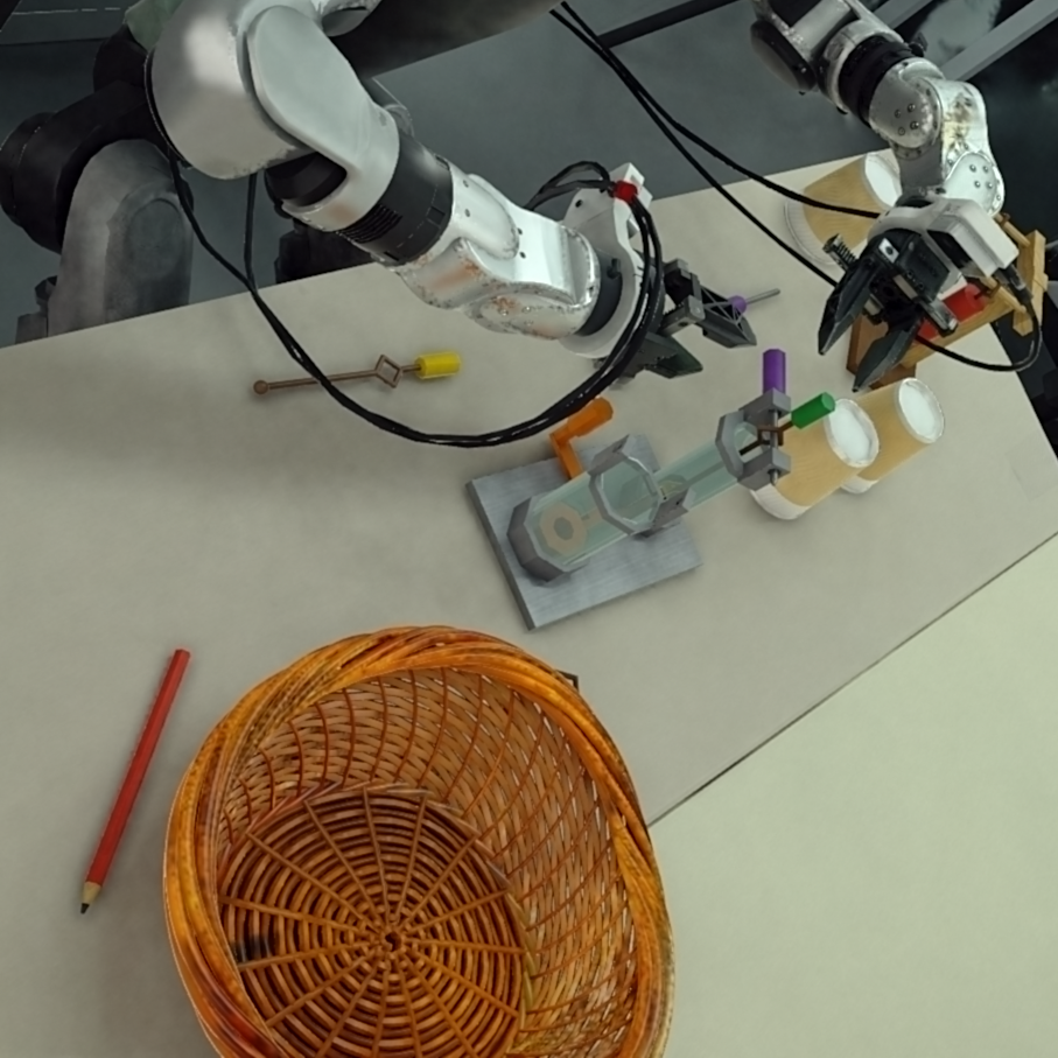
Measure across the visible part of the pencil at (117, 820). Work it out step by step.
True size ≈ 13.9 cm
Edges: (81, 914), (184, 648)
Size in pixels = √((184 − 81)² + (914 − 648)²) = 285 px
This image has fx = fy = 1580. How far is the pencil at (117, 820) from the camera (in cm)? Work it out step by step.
Distance = focal length × true size / size in pixels = 1580 × 13.9 / 285 = 77.1 cm
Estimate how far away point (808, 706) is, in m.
1.129
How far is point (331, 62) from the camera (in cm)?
70.4
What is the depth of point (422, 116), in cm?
220.4
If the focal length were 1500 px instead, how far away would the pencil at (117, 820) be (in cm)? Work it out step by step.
Distance = focal length × true size / size in pixels = 1500 × 13.9 / 285 = 73.2 cm
